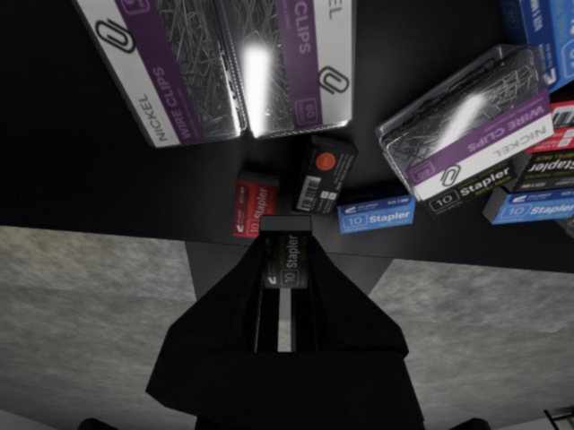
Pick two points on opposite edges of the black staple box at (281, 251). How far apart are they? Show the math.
Actual size ≈ 2.7 cm
Edge pixels: (261, 251), (310, 251)
Size in the image = 310 - 261 = 49 px
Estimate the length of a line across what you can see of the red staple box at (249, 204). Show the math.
Actual size ≈ 2.7 cm
Edge pixels: (235, 202), (275, 208)
Size in the image = √((275 - 235)² + (208 - 202)²) = 40 px
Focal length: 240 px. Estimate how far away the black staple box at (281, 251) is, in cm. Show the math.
Distance = focal length · actual size / size in the image = 240 · 2.7 / 49 = 13.2 cm
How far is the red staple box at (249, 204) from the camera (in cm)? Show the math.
Distance = focal length · actual size / size in the image = 240 · 2.7 / 40 = 16.2 cm
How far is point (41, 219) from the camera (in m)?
0.192
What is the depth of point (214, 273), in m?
0.772
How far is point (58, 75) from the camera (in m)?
0.125
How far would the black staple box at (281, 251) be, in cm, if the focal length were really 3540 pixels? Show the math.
Distance = focal length · actual size / size in the image = 3540 · 2.7 / 49 = 195.1 cm
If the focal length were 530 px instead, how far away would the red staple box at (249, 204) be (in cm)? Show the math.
Distance = focal length · actual size / size in the image = 530 · 2.7 / 40 = 35.8 cm
